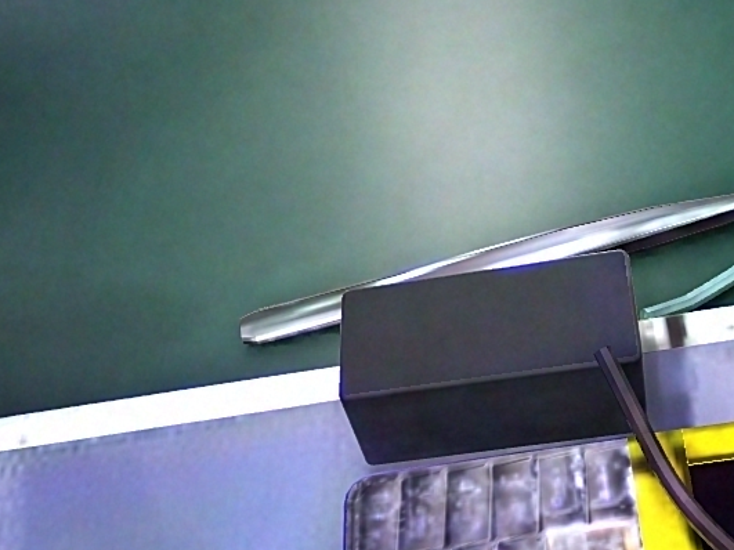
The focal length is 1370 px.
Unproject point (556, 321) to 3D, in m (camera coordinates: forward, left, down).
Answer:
(0.262, -0.036, 0.009)

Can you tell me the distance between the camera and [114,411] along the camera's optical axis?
11.97 inches

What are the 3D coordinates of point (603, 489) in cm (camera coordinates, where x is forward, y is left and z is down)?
(24.6, -4.3, 3.9)

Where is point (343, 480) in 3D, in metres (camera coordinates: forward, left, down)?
(0.278, 0.005, 0.042)

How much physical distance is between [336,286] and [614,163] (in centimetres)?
7.4

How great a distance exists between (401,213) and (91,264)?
78mm

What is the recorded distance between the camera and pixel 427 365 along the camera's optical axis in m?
0.262

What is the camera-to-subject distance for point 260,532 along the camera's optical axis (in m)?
0.275

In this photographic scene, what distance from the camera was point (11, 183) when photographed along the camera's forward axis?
373 millimetres

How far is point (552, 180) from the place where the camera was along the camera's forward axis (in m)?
0.334

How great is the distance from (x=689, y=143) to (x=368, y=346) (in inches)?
4.41

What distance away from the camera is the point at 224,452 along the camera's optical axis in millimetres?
289

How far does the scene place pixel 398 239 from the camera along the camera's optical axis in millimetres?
333

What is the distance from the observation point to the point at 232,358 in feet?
1.052

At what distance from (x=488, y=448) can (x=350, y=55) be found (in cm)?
14.2

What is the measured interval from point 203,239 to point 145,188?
26 mm

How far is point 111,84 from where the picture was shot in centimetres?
39.0
